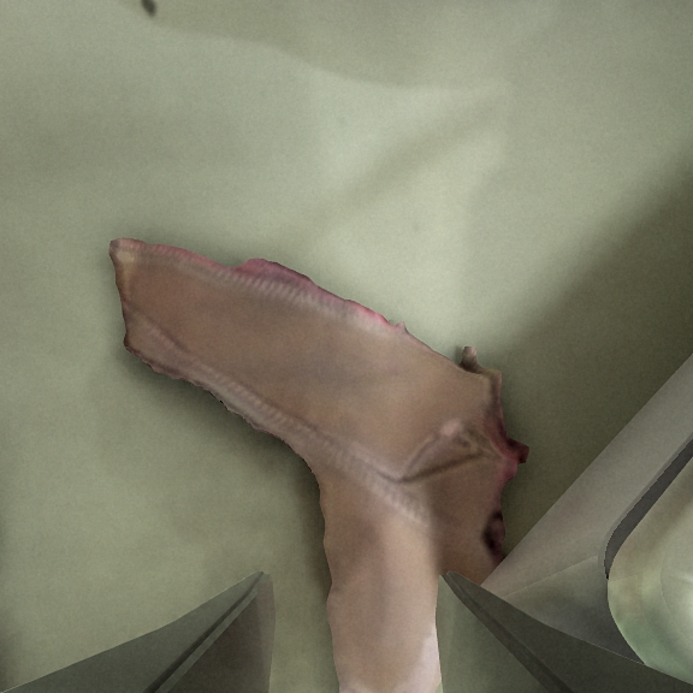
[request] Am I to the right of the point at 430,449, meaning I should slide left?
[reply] Nope
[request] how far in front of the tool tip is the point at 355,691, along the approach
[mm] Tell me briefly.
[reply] Roughly 6 mm.
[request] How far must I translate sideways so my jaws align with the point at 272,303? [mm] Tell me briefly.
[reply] Should be 20 mm left.
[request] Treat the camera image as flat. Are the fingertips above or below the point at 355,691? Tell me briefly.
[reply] The fingertips appear above the point at 355,691 in the camera image.
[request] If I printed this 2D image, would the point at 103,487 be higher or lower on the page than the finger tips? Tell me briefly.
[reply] The point at 103,487 is higher in the 2D image.
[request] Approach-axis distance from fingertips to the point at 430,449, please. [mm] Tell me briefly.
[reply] 50 mm ahead.
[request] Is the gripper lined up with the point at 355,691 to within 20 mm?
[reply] Nope
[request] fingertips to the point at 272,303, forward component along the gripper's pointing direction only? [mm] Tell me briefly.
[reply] Approx. 79 mm.
